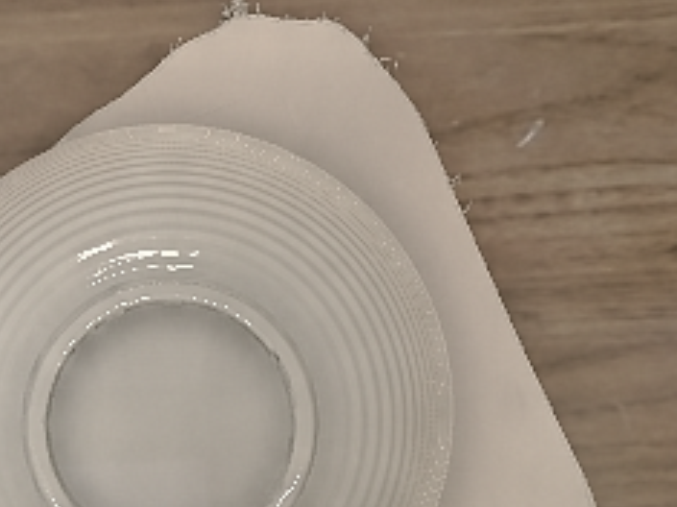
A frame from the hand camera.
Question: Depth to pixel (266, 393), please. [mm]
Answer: 251mm.

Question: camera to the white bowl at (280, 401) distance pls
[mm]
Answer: Roughly 251mm.

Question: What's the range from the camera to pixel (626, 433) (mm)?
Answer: Its depth is about 329mm.

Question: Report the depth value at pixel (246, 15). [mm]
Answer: Maybe 317mm.

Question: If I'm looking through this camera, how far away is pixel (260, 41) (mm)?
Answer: Somewhere near 319mm.

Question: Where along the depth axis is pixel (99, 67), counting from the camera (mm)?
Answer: About 316mm.

